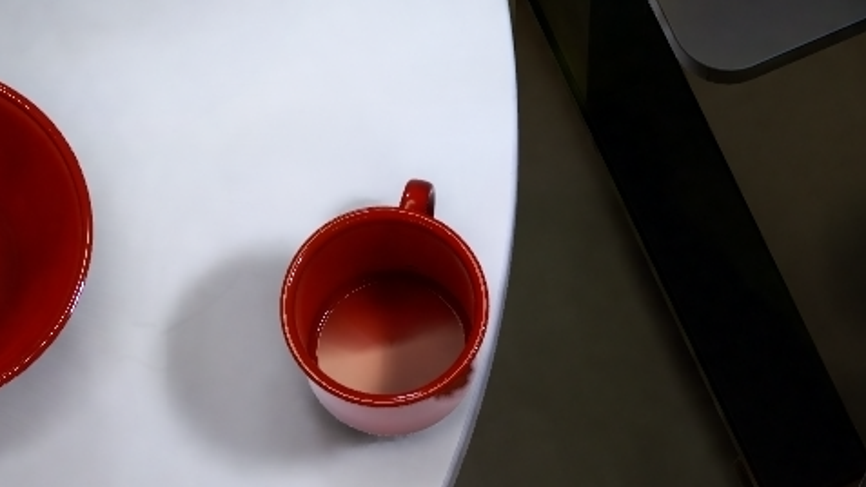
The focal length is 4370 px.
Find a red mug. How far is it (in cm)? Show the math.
Pixel: (402, 306)
Edges: (299, 365), (482, 271)
Size in pixels = sqrt((482 - 299)**2 + (365 - 271)**2) = 206 px
True size ~ 9.0 cm
Distance from the camera = focal length * true size / size in pixels = 4370 * 9.0 / 206 = 190.9 cm
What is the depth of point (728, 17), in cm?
191.4
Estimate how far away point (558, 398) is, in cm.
273.7
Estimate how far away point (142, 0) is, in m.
2.05
